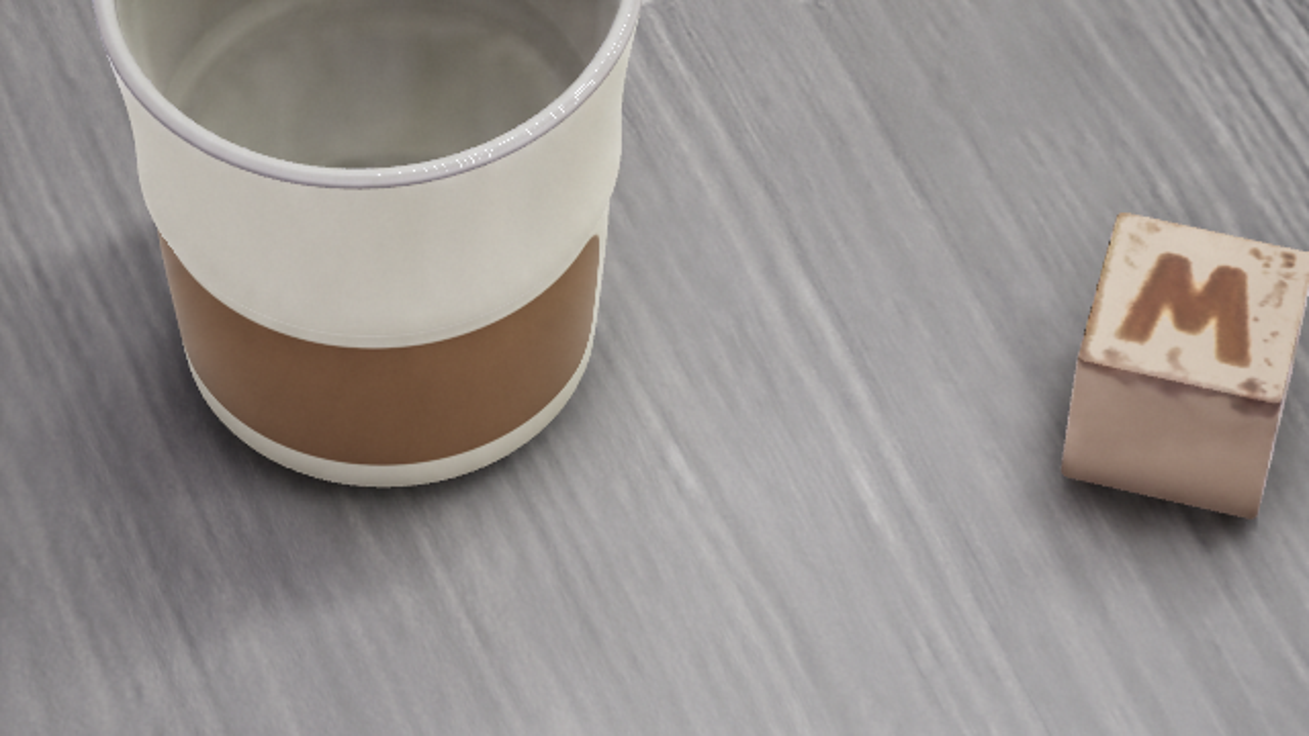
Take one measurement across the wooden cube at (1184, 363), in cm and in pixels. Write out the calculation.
Actual size ≈ 4.1 cm
Edge pixels: (1154, 496), (1214, 232)
Apparent size = √((1214 - 1154)² + (496 - 232)²) = 271 px
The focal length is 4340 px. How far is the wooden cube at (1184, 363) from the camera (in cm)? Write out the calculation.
Distance from the camera = focal length · actual size / apparent size = 4340 · 4.1 / 271 = 65.7 cm
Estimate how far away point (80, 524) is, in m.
0.657
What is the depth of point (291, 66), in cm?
67.1
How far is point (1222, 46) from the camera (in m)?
0.719
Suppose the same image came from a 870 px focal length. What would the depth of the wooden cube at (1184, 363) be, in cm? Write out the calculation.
Distance from the camera = focal length · actual size / apparent size = 870 · 4.1 / 271 = 13.2 cm
